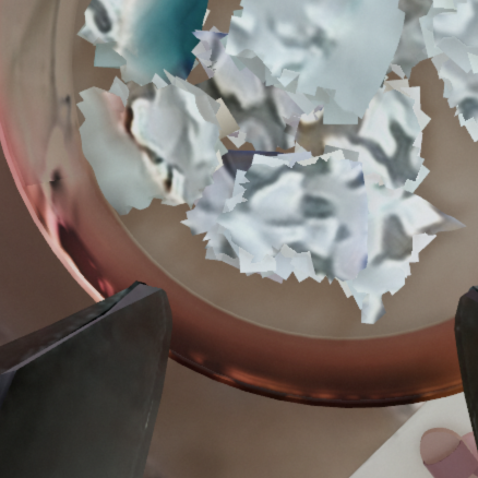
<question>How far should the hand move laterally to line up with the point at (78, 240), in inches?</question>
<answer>4in to the left, roughly.</answer>
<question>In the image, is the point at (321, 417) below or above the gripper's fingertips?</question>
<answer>In the image, the point at (321, 417) is below the gripper's fingertips.</answer>
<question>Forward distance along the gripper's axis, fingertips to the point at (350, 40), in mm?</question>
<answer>164mm.</answer>
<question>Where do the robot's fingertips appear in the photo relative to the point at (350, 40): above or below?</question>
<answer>The robot's fingertips appear below the point at (350, 40) in the photo.</answer>
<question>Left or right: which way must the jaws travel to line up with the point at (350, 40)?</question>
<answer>Right, as far as I can tell.</answer>
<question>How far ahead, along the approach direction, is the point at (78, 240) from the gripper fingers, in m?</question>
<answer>About 0.10m along the axis.</answer>
